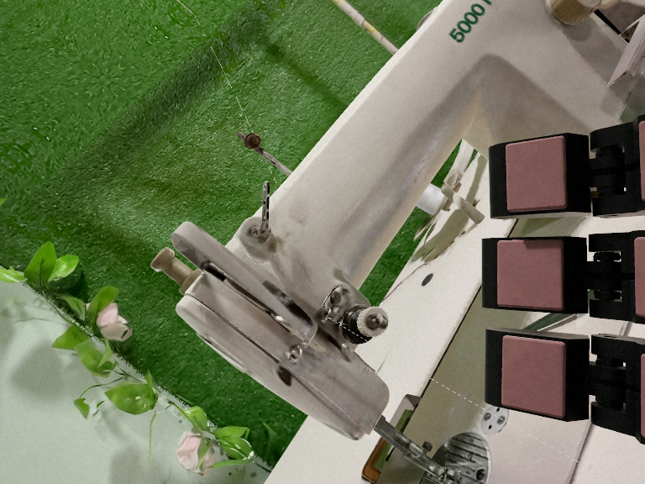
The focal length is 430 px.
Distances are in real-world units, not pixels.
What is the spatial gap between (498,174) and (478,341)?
26.8cm

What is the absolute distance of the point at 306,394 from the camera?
0.810 ft

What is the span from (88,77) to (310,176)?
2.106 ft

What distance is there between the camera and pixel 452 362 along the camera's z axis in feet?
1.29

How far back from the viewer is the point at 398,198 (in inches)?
11.67

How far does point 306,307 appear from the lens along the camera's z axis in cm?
25.5

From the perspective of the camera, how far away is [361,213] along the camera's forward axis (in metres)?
0.28

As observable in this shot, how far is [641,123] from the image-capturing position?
0.404 ft

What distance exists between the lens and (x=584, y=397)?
0.14 metres

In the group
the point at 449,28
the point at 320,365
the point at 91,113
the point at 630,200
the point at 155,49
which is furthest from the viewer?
the point at 155,49

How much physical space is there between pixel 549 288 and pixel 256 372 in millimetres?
174

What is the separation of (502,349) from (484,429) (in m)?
0.19

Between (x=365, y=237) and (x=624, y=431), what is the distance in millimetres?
176

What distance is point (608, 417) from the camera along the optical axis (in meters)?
0.13

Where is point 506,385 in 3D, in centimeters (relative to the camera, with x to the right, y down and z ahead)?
(6.2, 4.8, 14.3)

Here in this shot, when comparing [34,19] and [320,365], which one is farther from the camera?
[34,19]

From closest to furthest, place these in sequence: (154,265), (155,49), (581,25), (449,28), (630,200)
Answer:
1. (630,200)
2. (154,265)
3. (449,28)
4. (581,25)
5. (155,49)

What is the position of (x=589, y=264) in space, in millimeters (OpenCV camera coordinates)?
(90, 7, 143)

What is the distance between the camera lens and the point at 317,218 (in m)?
0.27

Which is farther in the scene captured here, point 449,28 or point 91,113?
point 91,113

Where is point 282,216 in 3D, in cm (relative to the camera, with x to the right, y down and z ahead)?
(-2.5, -1.6, 27.0)

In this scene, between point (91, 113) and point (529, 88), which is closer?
point (529, 88)

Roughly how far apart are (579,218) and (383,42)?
50.2 cm
